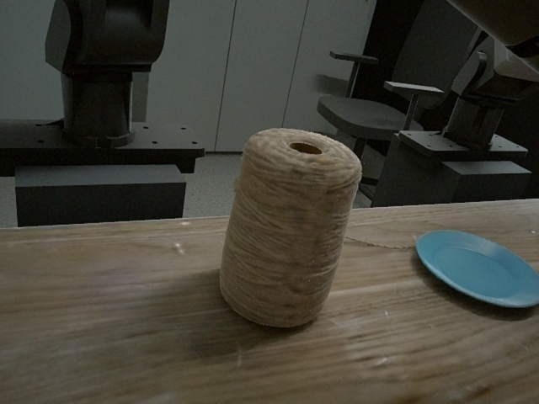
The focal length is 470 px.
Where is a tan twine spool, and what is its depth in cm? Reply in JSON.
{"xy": [293, 179], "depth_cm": 24.0}
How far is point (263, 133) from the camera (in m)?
0.272
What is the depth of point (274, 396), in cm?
24.0
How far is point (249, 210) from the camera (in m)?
0.259
